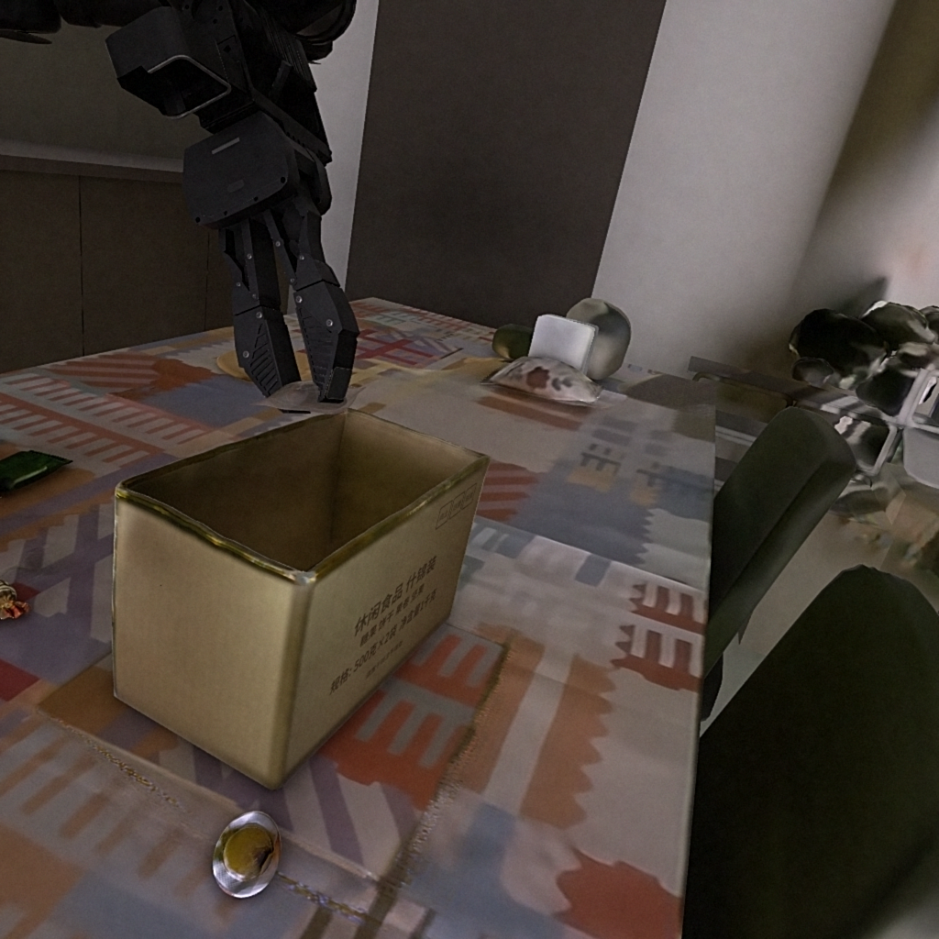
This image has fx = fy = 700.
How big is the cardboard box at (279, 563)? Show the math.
Real size ≈ 26.3 cm
Opposite edges: (228, 764), (318, 415)
Size in pixels = √((318 - 228)² + (764 - 415)²) = 360 px
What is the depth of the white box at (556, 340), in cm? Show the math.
Real size ≈ 11.9 cm
Opposite edges: (533, 334), (592, 350)
Size in pixels = √((592 - 533)² + (350 - 334)²) = 61 px
Depth = focal length × real size / size in pixels = 700 × 11.9 / 61 = 136.6 cm
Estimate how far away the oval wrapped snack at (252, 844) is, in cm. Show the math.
Real size ≈ 4.4 cm
Opposite edges: (228, 893), (267, 814)
Size in pixels = √((267 - 228)² + (893 - 814)²) = 88 px
Depth = focal length × real size / size in pixels = 700 × 4.4 / 88 = 35.0 cm
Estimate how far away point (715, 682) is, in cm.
104.6
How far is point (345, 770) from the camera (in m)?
0.440
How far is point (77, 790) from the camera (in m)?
0.392
